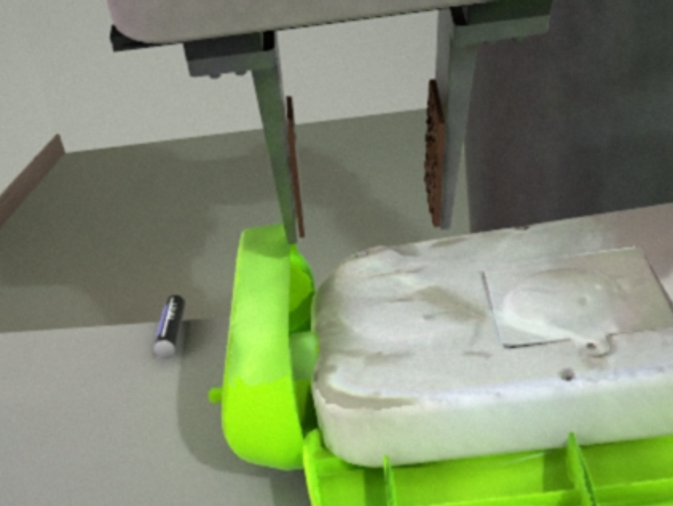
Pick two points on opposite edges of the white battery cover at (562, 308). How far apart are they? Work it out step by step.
Physical size ≈ 5.5 cm
Endpoints: (494, 317), (664, 296)
Size in the image = sqrt((664 - 494)^2 + (317 - 296)^2) = 171 px
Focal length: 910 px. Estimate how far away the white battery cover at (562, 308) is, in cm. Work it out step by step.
Depth = focal length * physical size / size in the image = 910 * 5.5 / 171 = 29.3 cm
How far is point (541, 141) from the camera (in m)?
0.532
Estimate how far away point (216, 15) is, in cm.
25.8
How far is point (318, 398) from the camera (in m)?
0.307
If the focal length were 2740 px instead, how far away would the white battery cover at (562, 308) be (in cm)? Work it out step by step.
Depth = focal length * physical size / size in the image = 2740 * 5.5 / 171 = 88.1 cm
